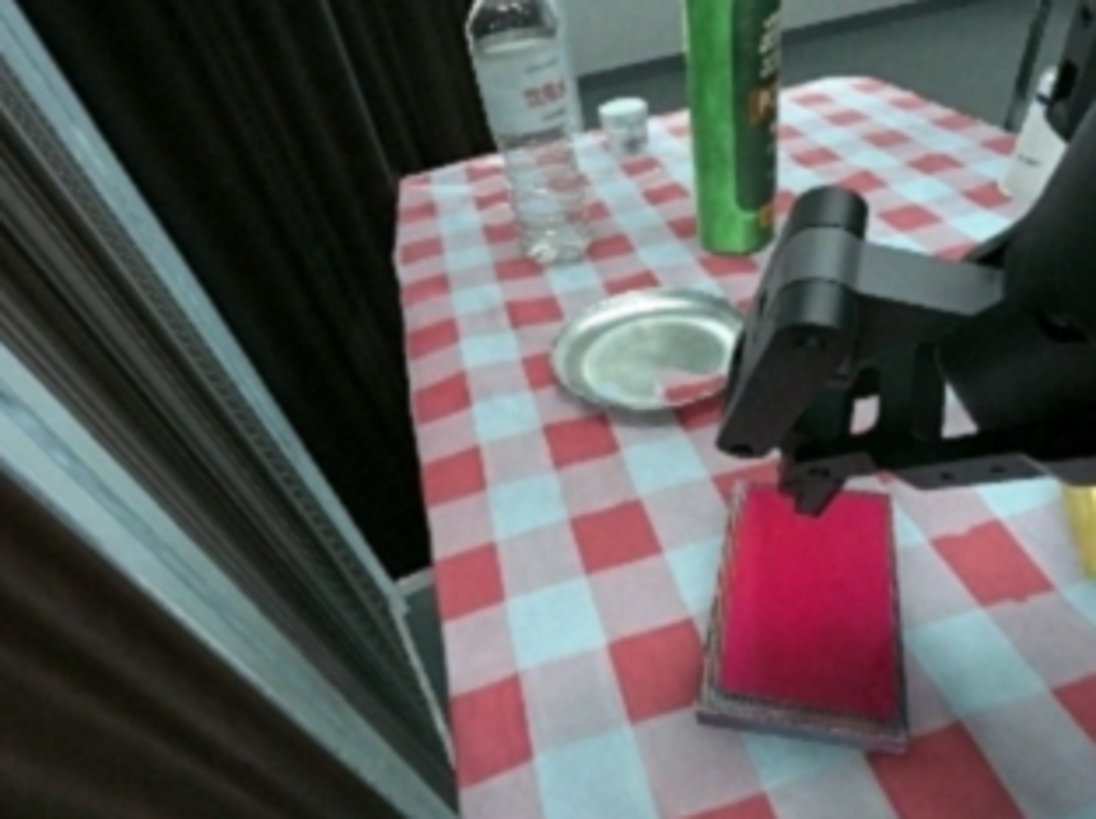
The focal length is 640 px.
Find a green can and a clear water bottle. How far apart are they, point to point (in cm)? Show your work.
Green can: pixel (740, 173), depth ≈ 48.0 cm
Clear water bottle: pixel (551, 197), depth ≈ 51.1 cm
Difference in the image plane ≈ 14.6 cm
Depth difference = 51.1 − 48.0 = 3.1 cm
Total distance = √(difference in the image plane² + depth difference²) = √(14.6² + 3.1²) = 14.9 cm
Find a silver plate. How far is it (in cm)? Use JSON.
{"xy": [607, 330], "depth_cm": 46.8}
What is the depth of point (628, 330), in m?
0.466
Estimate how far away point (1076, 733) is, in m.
0.239
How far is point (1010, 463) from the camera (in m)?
0.108
